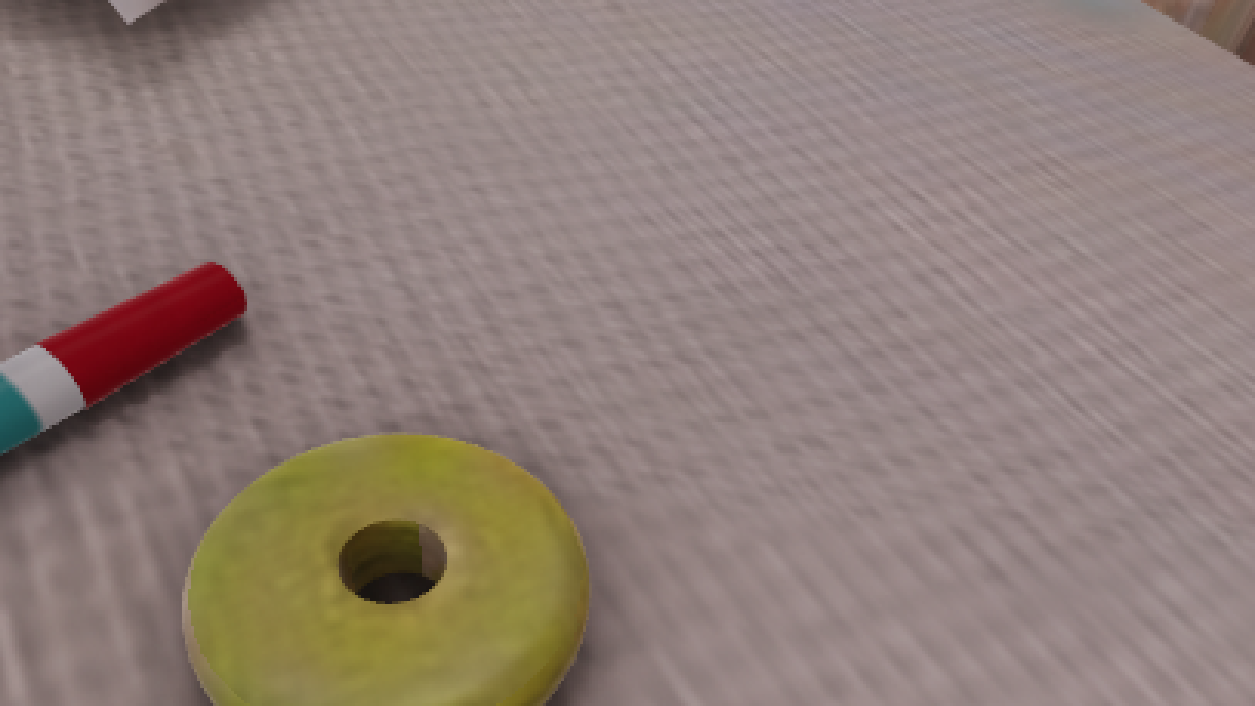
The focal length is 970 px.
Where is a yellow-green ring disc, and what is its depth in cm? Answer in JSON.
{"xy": [504, 578], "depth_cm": 16.7}
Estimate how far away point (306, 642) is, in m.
0.15
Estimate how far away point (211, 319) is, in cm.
20.9
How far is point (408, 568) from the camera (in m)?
0.18
